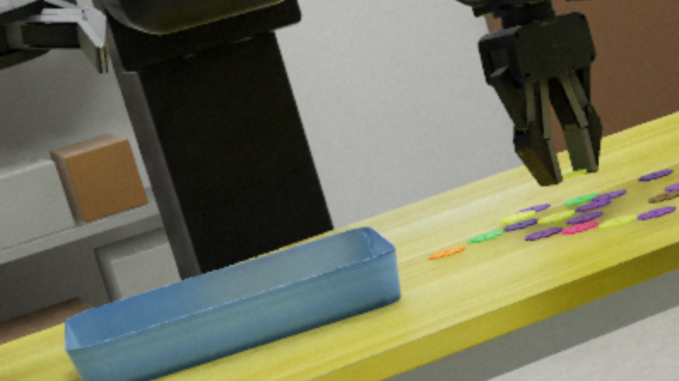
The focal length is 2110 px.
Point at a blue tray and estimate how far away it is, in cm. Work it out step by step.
Location: (353, 279)
Endpoints: (70, 360), (396, 259)
Size in the image = sqrt((396 - 70)^2 + (360 - 259)^2) = 341 px
True size ≈ 25.6 cm
Distance = focal length * true size / size in the image = 2110 * 25.6 / 341 = 158.4 cm
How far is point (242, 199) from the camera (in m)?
2.181
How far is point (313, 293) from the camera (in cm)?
160.3
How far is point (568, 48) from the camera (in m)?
1.747
